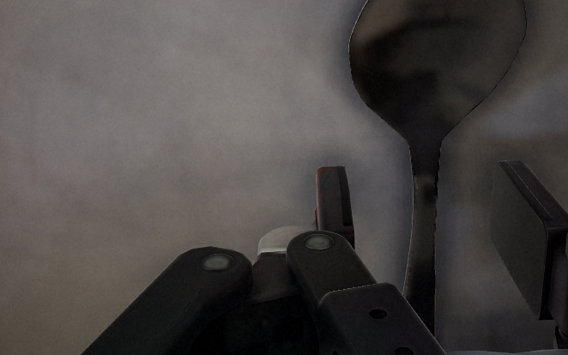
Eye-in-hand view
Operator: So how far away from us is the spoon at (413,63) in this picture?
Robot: 159 mm.
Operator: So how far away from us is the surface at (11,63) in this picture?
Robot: 163 mm.
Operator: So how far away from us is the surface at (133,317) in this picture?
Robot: 106 mm.
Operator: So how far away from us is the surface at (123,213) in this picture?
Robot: 189 mm.
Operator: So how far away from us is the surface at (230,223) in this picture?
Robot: 191 mm.
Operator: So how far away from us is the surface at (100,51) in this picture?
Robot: 161 mm.
